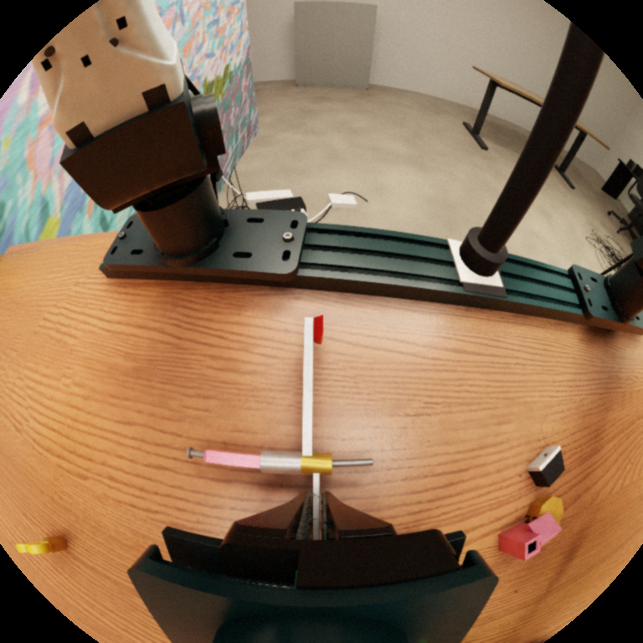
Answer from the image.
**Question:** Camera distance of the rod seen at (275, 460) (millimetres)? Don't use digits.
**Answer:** One hundred thirty-six millimetres

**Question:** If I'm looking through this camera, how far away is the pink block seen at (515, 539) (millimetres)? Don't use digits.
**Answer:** One hundred eleven millimetres

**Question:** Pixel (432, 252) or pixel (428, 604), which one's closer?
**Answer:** Pixel (428, 604)

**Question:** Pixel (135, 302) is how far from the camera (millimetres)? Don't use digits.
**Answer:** Two hundred fourteen millimetres

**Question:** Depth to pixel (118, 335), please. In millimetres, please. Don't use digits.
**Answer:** One hundred ninety-nine millimetres

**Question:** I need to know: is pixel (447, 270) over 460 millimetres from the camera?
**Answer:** No

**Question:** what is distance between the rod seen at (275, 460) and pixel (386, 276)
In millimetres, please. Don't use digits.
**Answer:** One hundred fifty-three millimetres

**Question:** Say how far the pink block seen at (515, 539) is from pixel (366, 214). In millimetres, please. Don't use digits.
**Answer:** One thousand three hundred ninety-five millimetres

